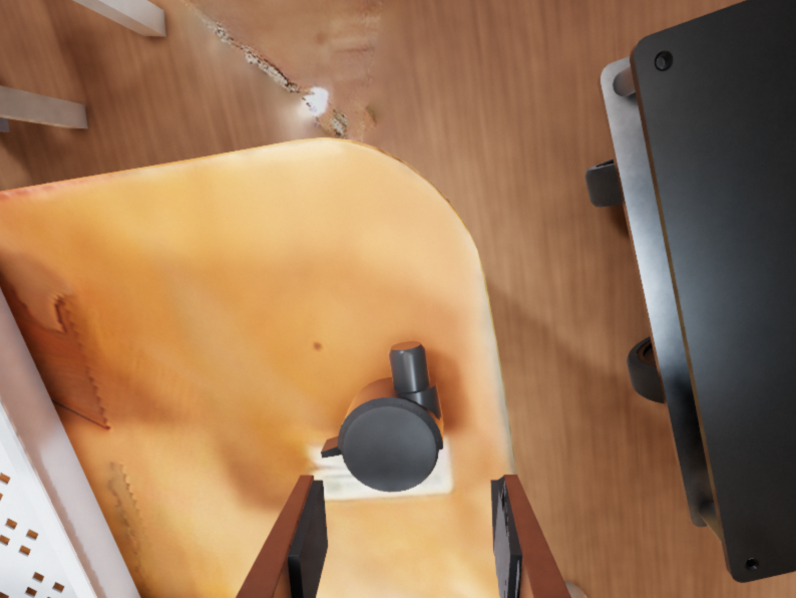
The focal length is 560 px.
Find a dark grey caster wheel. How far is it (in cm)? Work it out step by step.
Position in the image: (407, 413)
Endpoints: (361, 482), (430, 377)
Size in pixels = √((430 − 361)² + (482 − 377)²) = 126 px
Actual size ≈ 4.5 cm
Depth = focal length × actual size / size in pixels = 560 × 4.5 / 126 = 20.0 cm
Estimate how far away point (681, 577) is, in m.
0.97
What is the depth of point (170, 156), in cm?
78.8
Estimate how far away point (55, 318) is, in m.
0.22
